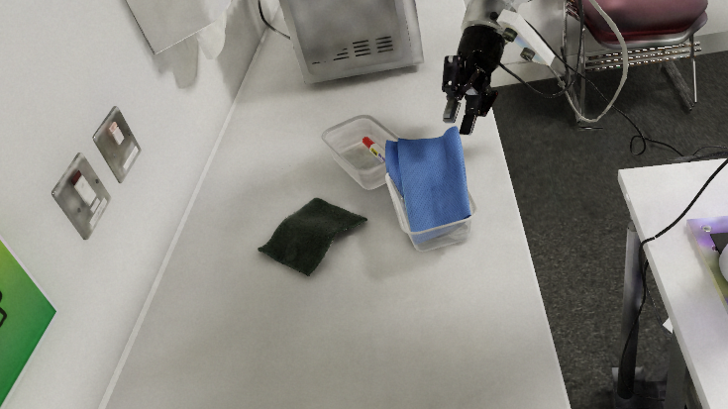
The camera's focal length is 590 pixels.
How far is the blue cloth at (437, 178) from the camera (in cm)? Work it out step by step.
True span ≈ 11.7 cm
Opposite edges: (396, 187), (465, 172)
Span in pixels = √((465 - 396)² + (187 - 172)²) = 71 px
Depth = focal length × true span / span in pixels = 590 × 11.7 / 71 = 97.2 cm
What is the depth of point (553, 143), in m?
2.59
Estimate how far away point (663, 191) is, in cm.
111.5
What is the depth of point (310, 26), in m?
1.28
